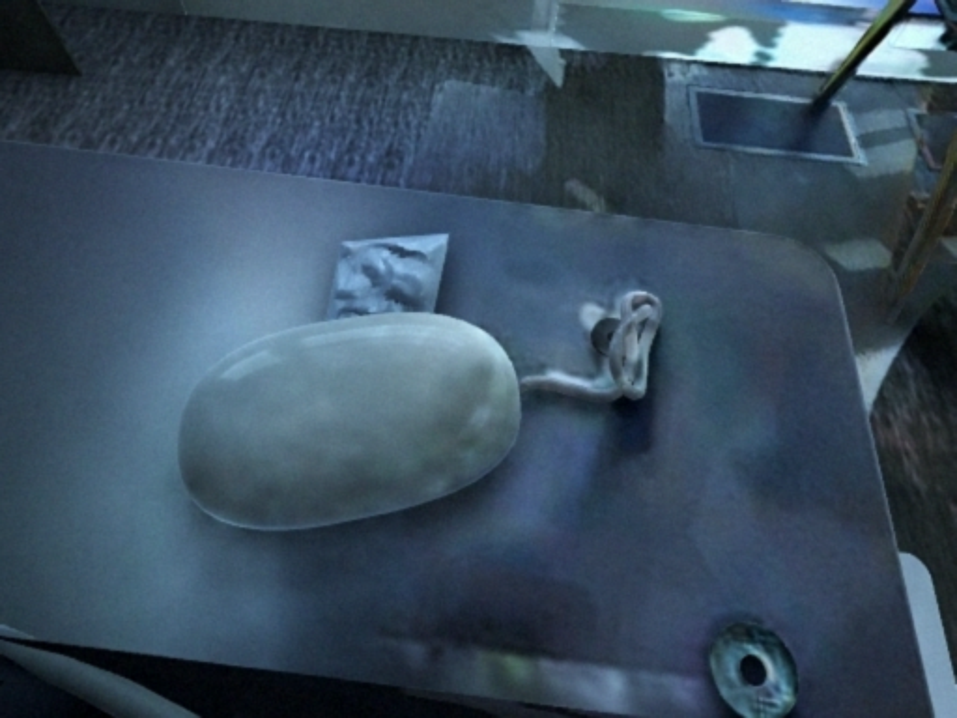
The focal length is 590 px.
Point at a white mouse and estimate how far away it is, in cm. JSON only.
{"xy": [415, 419], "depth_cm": 13.7}
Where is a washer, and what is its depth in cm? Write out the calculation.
Pixel: (741, 700)
Opposite edges: (708, 670), (798, 670)
Apparent size = 798 - 708 = 90 px
Physical size ≈ 2.1 cm
Distance = focal length · physical size / apparent size = 590 · 2.1 / 90 = 13.8 cm
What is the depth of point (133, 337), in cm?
17.5
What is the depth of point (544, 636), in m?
0.143
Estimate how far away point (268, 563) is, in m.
0.147
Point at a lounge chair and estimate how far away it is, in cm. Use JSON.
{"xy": [924, 32], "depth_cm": 129.6}
